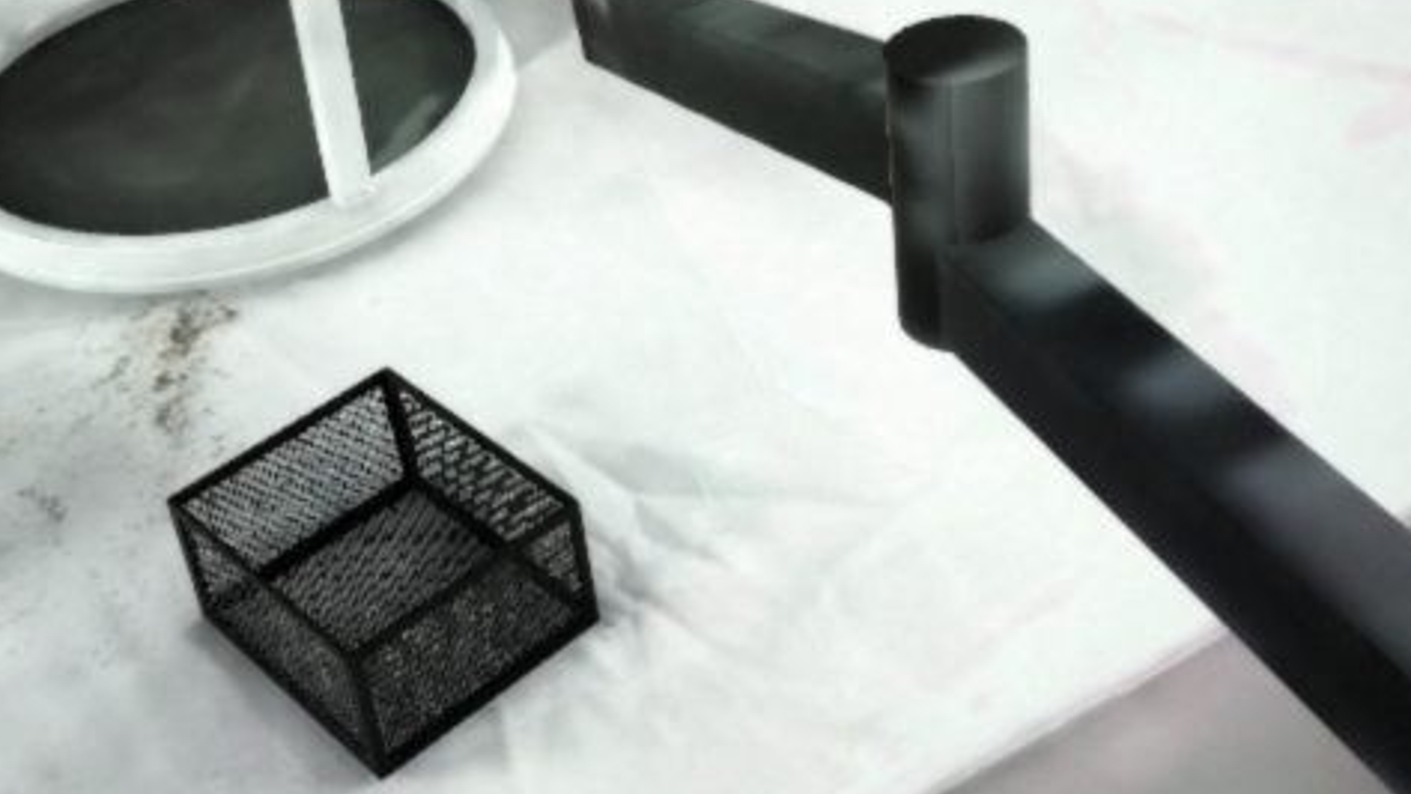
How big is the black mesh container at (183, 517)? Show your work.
Actual size ~ 12.4 cm
Edge pixels: (290, 423), (492, 698)
Size in the image = sqrt((492 - 290)**2 + (698 - 423)**2) = 341 px
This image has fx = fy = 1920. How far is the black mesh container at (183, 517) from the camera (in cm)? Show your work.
Depth = focal length * actual size / size in the image = 1920 * 12.4 / 341 = 69.8 cm
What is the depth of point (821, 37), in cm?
41.1
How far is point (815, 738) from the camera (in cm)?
62.9
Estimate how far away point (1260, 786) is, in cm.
68.1
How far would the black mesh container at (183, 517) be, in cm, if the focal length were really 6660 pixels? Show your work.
Depth = focal length * actual size / size in the image = 6660 * 12.4 / 341 = 242.2 cm
